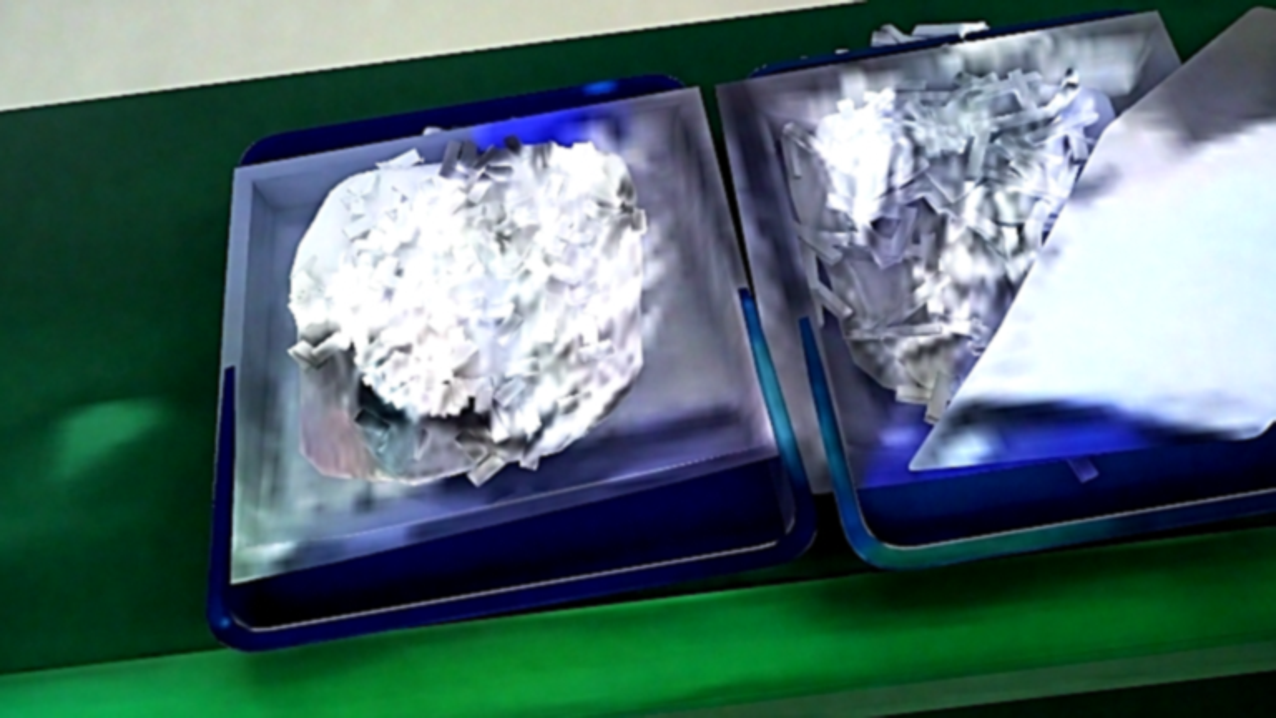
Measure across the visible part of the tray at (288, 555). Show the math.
Physical size ~ 25.8 cm
Opposite edges: (219, 401), (757, 311)
Size in the image = sqrt((757 - 219)**2 + (401 - 311)**2) = 545 px
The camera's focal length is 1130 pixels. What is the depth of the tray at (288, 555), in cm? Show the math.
Depth = focal length * physical size / size in the image = 1130 * 25.8 / 545 = 53.5 cm
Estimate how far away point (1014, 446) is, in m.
0.48
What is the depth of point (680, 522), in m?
0.51
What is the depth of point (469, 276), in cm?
55.7
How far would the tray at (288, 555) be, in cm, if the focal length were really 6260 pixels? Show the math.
Depth = focal length * physical size / size in the image = 6260 * 25.8 / 545 = 296.3 cm
